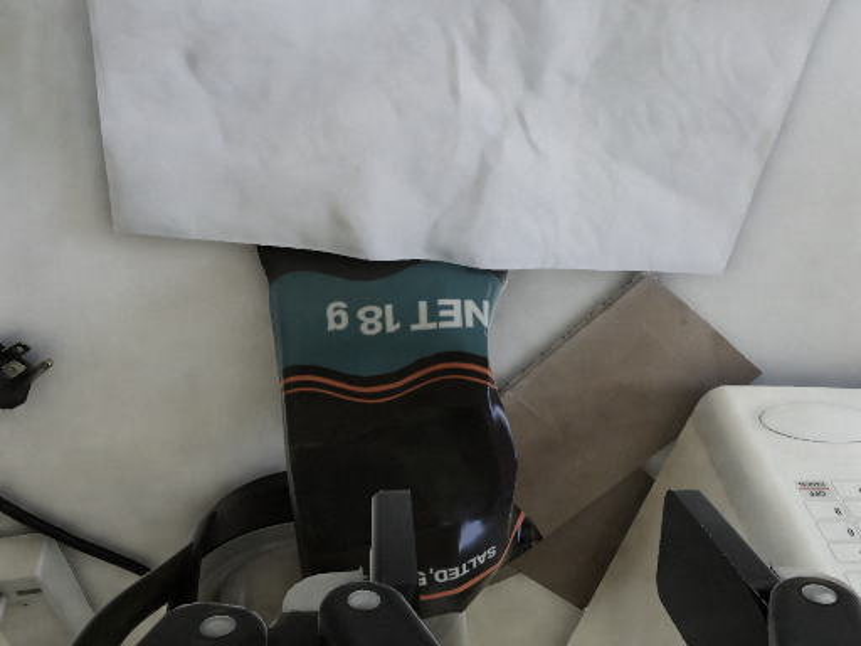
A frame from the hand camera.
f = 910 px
Your fingertips get to the spot at pixel [683, 10] if you move the hand 0.092m to the right, 0.115m up and 0.210m forward.
In the left-right direction, the black power cord at [39, 525] is displaced from the claw by 0.212m to the left.
The Euclidean distance from the gripper fingertips to the spot at pixel [337, 429] is 0.230m.
For alignment with the spot at pixel [132, 475], the direction of travel is left.
